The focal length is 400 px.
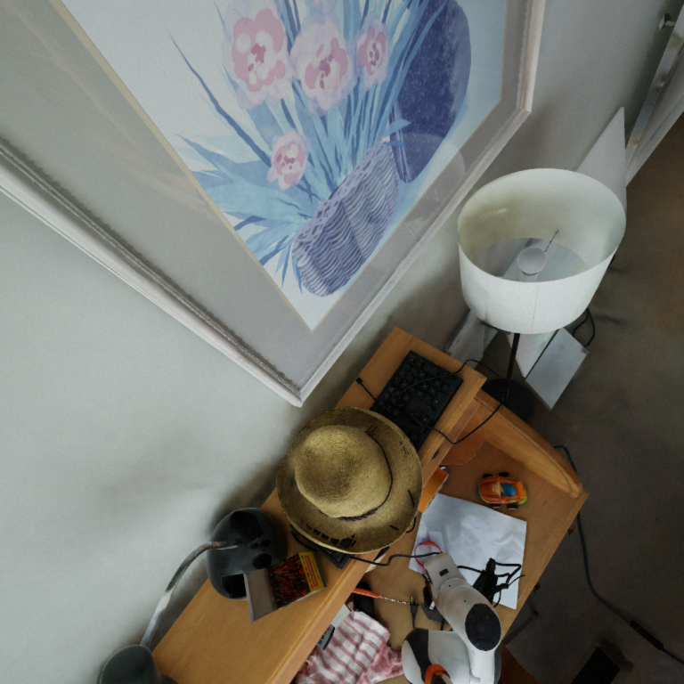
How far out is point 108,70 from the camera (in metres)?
0.322

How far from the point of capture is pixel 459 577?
2.875ft

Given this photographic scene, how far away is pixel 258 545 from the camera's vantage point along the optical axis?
756 millimetres

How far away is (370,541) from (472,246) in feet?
2.509

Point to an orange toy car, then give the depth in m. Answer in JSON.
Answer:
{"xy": [504, 490], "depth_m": 1.079}

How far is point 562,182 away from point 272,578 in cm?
103.0

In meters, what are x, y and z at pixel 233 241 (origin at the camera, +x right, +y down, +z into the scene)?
(-0.136, -0.126, 0.498)

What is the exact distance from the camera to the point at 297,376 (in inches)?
30.13

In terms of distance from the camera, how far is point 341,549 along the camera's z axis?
0.760m

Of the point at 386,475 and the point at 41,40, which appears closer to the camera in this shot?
the point at 41,40

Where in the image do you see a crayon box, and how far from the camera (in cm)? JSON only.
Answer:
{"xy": [262, 606], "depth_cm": 64.4}

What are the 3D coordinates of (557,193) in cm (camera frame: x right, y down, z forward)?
(51.4, -35.3, 94.1)

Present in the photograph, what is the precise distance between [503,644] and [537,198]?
134.7 centimetres

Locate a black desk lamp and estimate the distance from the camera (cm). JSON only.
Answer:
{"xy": [236, 537], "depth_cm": 75.5}

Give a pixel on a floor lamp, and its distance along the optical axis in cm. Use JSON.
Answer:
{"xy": [521, 304], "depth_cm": 85.3}

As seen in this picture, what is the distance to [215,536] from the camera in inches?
30.71

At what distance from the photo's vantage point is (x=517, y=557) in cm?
103.3

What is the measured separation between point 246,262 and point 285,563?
540mm

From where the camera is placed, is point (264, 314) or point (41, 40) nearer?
point (41, 40)

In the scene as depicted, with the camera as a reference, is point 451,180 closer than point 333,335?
No

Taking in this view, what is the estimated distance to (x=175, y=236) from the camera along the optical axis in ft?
1.426

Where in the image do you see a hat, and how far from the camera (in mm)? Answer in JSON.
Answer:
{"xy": [324, 443], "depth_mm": 749}
